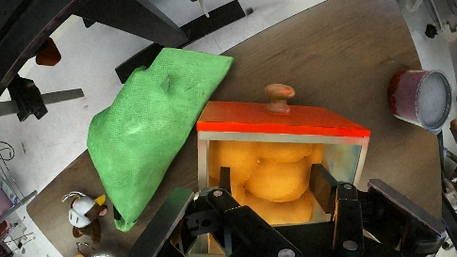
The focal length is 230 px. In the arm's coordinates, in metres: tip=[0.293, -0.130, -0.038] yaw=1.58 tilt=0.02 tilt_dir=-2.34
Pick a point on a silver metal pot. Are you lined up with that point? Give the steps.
Silver metal pot: pixel (112, 249)
Where the gripper would land: (261, 151)
Error right in the picture ≈ -0.197 m
Error up in the picture ≈ -0.145 m
Picture right, in the arm's axes = (cos(yaw), sin(yaw)) = (cos(1.58), sin(1.58)) = (-0.009, 1.000)
Picture up, in the arm's axes = (-sin(yaw), cos(yaw)) = (-1.000, -0.009)
Move = error right · picture right + error up · picture up = -0.197 · (-0.009, 1.000) + (-0.145) · (-1.000, -0.009) = (0.147, -0.196) m
Target = tip + move = (0.293, -0.130) + (0.147, -0.196) = (0.440, -0.326) m
Distance to move = √(0.147² + (-0.196)²) = 0.245 m
Lined up (within 0.02 m)? 0.245 ≥ 0.02, so no
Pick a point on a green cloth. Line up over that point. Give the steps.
Green cloth: pixel (127, 153)
Where the gripper would land: (261, 151)
Error right in the picture ≈ -0.131 m
Error up in the picture ≈ 0.003 m
Picture right, in the arm's axes = (cos(yaw), sin(yaw)) = (cos(1.58), sin(1.58)) = (-0.009, 1.000)
Picture up, in the arm's axes = (-sin(yaw), cos(yaw)) = (-1.000, -0.009)
Move = error right · picture right + error up · picture up = -0.131 · (-0.009, 1.000) + 0.003 · (-1.000, -0.009) = (-0.002, -0.131) m
Target = tip + move = (0.293, -0.130) + (-0.002, -0.131) = (0.291, -0.261) m
Distance to move = √((-0.002)² + (-0.131)²) = 0.131 m
Lined up before the move (within 0.02 m)? 0.131 ≥ 0.02, so no
